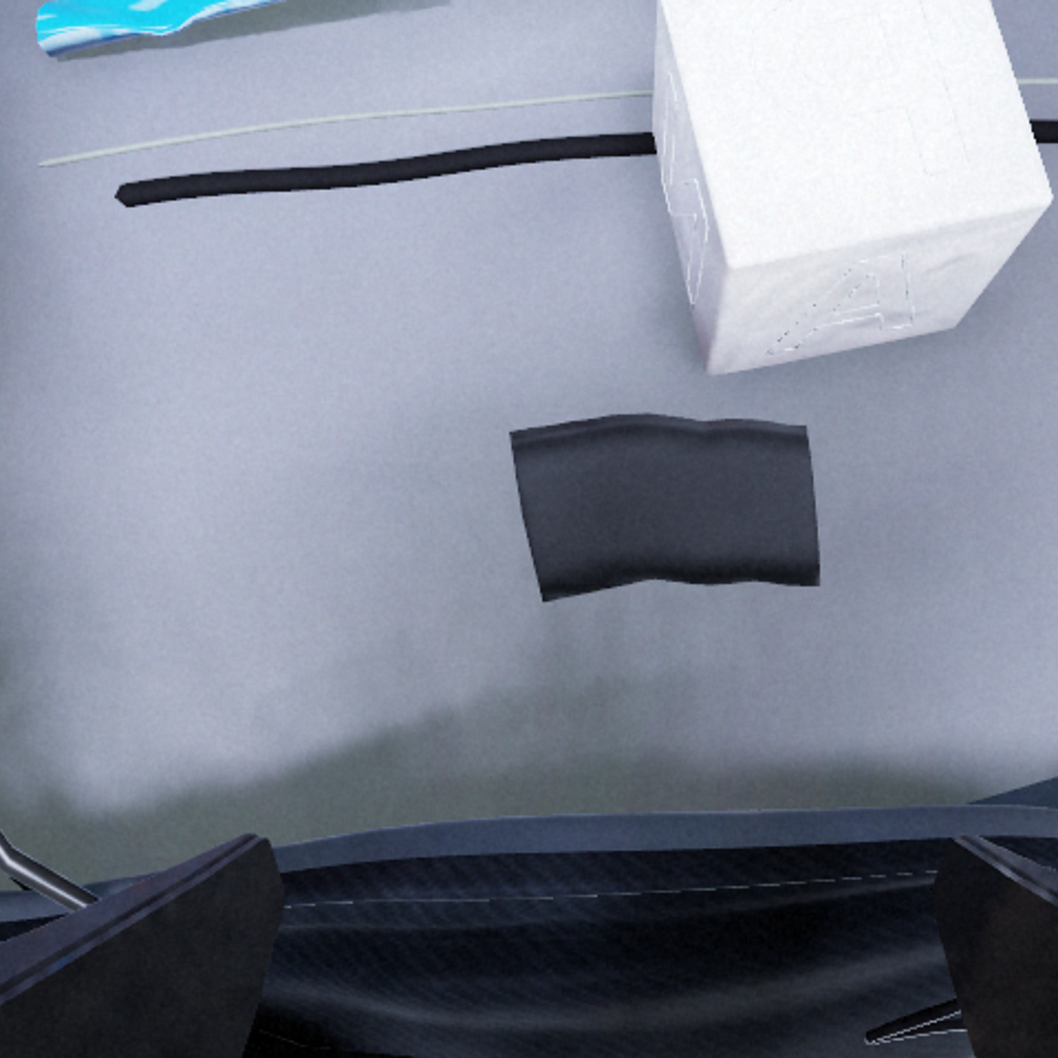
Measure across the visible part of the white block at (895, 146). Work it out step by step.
Physical size ≈ 6.5 cm
Edges: (665, 192), (1029, 120)
Apparent size = √((1029 − 665)² + (192 − 120)²) = 371 px
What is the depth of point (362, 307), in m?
0.207
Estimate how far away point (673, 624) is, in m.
0.209
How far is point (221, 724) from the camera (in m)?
0.190
